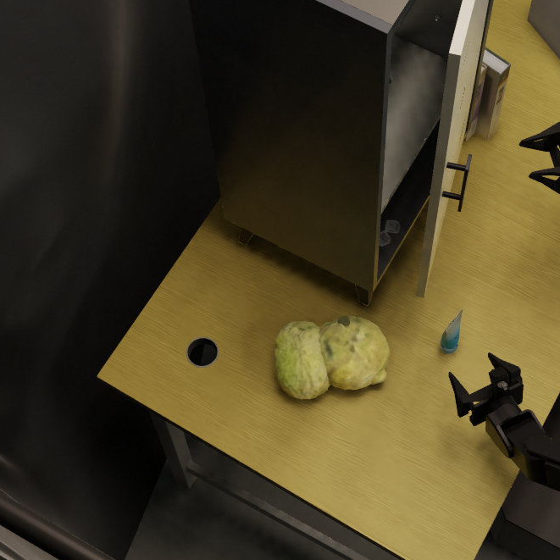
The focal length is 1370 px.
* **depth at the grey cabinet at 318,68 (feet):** 6
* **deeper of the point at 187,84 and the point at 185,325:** point at 187,84
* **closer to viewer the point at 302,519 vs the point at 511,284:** point at 511,284
